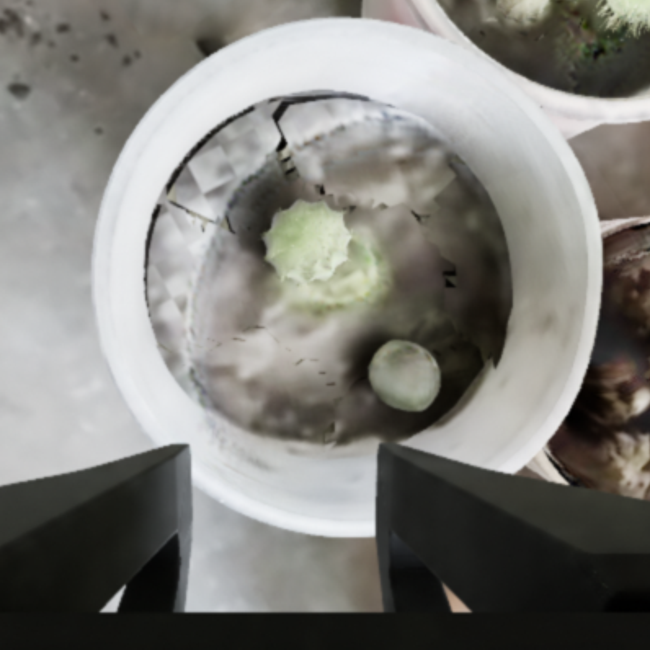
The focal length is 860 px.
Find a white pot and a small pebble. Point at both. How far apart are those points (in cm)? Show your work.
White pot: at (461, 102), depth ≈ 20.1 cm
Small pebble: at (410, 384), depth ≈ 20.2 cm
Difference across the image ≈ 6.7 cm
Depth difference = 20.2 − 20.1 = 0.1 cm
Total distance = √(difference across the image² + depth difference²) = √(6.7² + 0.1²) = 6.7 cm
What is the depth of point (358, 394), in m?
0.215
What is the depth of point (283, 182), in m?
0.209
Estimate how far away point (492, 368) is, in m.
0.215
